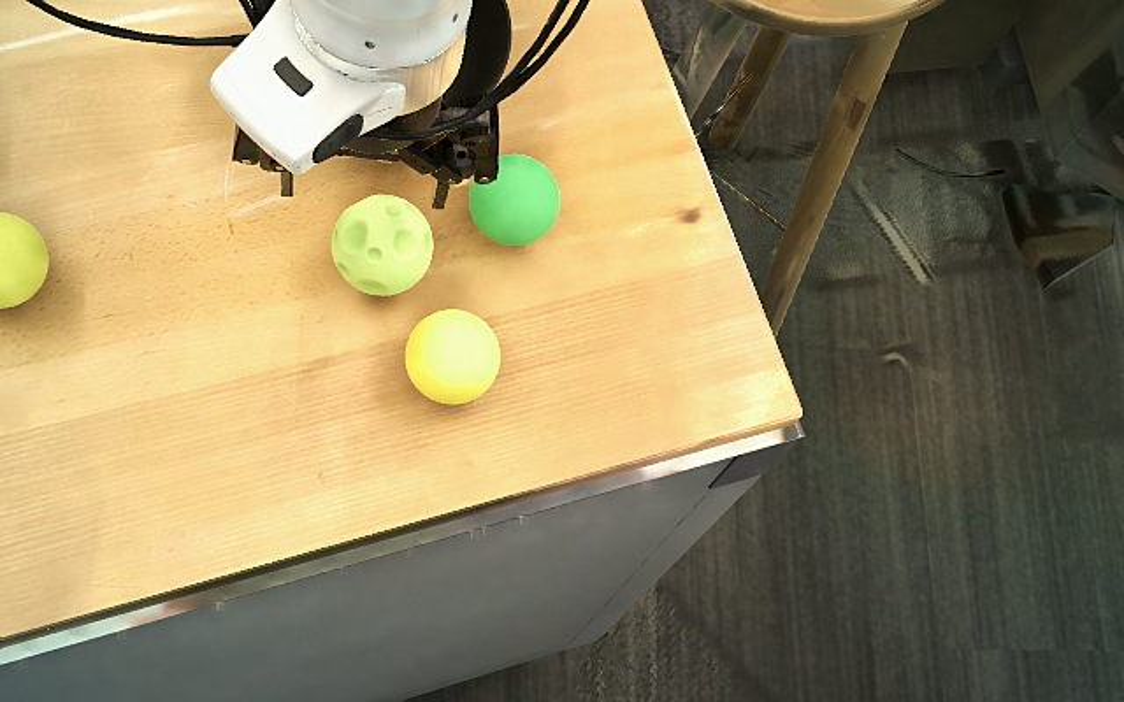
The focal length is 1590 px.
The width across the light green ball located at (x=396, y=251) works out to 0.064 meters.
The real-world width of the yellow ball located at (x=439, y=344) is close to 0.059 meters.
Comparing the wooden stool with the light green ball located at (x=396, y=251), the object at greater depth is the wooden stool.
